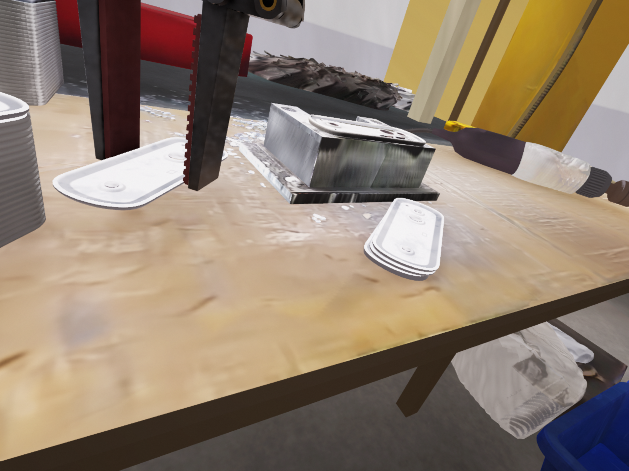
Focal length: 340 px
point (14, 58) depth beyond the white plate at (131, 169) = 74 mm.
point (476, 372) depth beyond the metal block at (370, 145) = 751 mm.
point (570, 354) depth beyond point (300, 144) = 671 mm.
point (435, 216) depth beyond point (94, 84) = 100 mm.
measured depth of point (130, 101) = 163 mm.
straight-line distance the metal block at (370, 145) to the white plate at (131, 169) = 150 mm.
